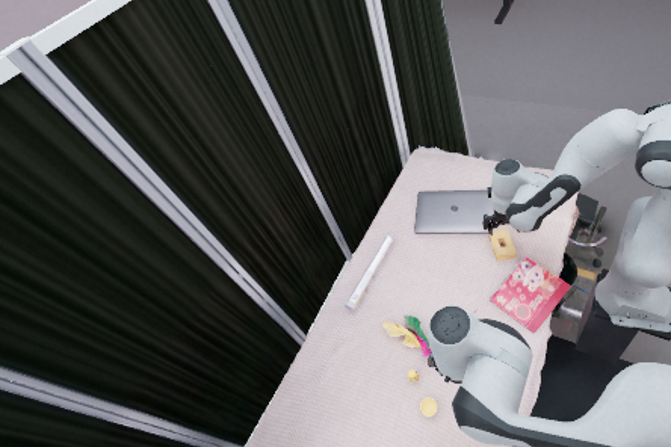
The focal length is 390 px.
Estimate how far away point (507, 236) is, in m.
1.45
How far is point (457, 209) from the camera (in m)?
1.59
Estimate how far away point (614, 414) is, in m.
0.51
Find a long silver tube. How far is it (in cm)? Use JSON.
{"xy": [361, 287], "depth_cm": 142.5}
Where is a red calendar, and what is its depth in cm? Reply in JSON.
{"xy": [540, 296], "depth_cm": 130.0}
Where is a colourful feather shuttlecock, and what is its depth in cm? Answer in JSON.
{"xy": [413, 340], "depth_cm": 127.8}
